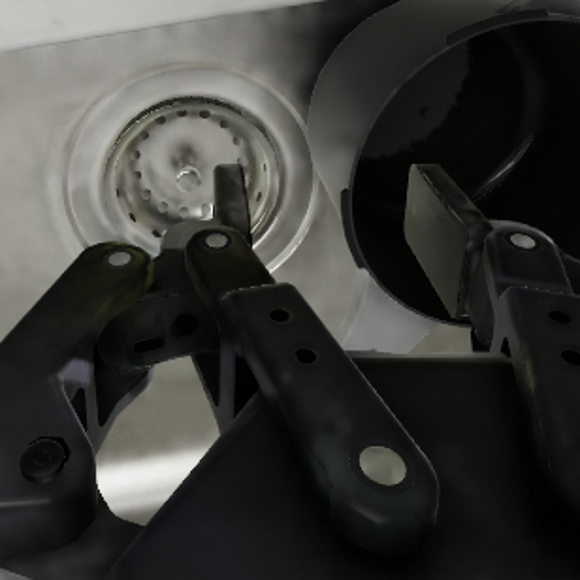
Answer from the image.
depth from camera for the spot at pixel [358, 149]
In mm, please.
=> 207mm
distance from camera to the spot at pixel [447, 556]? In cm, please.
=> 8.0cm
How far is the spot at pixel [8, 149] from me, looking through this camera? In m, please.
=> 0.258m
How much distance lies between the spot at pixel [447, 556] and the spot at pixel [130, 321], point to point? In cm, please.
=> 6.2cm
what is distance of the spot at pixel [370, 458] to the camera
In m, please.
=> 0.080m
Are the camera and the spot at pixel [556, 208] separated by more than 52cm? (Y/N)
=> N
